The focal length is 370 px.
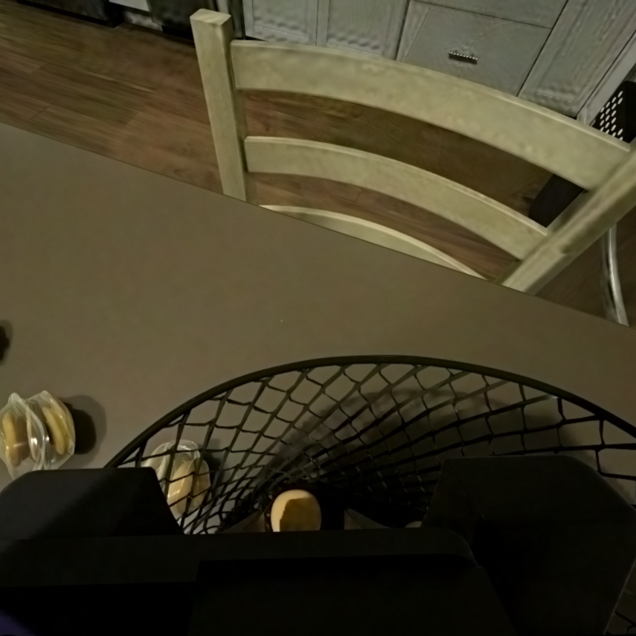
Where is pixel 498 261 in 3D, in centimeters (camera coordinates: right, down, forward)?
(70.2, -22.4, 146.8)

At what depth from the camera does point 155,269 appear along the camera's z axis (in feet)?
0.82

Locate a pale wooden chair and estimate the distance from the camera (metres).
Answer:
(569,155), 0.352 metres

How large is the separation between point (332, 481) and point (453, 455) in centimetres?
6.9

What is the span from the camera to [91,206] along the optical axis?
276mm

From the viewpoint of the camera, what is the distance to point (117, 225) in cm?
26.8

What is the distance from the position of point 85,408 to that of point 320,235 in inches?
7.52

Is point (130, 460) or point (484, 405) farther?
point (484, 405)

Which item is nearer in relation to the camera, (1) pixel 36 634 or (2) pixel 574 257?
(1) pixel 36 634

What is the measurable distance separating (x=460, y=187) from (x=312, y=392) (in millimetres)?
339

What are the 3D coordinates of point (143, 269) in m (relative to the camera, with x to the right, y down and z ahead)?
(-0.123, -0.034, 0.250)

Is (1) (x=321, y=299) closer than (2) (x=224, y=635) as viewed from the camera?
No

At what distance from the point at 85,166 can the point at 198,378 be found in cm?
22.4

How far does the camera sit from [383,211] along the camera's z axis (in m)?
1.56

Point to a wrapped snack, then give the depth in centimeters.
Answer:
(21, 433), 16.4 centimeters

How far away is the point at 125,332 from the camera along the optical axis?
0.23 meters

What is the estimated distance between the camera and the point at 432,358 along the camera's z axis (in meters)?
0.12

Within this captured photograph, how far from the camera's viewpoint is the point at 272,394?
214 mm

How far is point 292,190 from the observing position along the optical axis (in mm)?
1593

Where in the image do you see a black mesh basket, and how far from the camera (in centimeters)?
(320, 491), 18.8 centimeters
